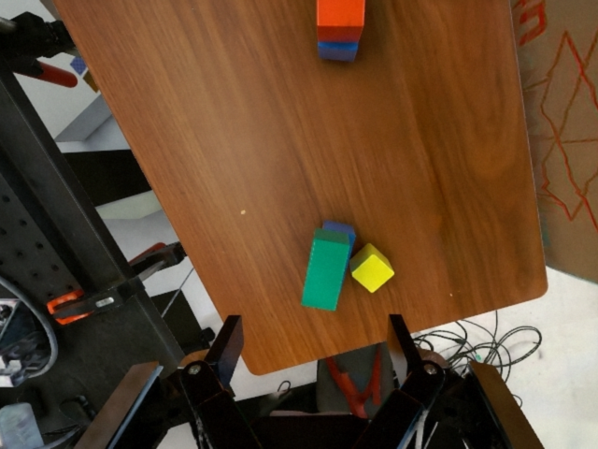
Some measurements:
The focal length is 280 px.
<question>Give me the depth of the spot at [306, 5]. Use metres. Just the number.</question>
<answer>0.217</answer>
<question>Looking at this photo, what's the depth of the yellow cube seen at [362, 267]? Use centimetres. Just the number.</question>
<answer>24.3</answer>
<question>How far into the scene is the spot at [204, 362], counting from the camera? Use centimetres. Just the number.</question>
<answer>12.5</answer>
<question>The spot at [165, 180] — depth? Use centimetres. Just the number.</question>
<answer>27.1</answer>
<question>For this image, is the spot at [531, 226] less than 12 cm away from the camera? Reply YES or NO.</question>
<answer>NO</answer>
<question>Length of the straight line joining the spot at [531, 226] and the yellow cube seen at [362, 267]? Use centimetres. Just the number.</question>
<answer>17.0</answer>
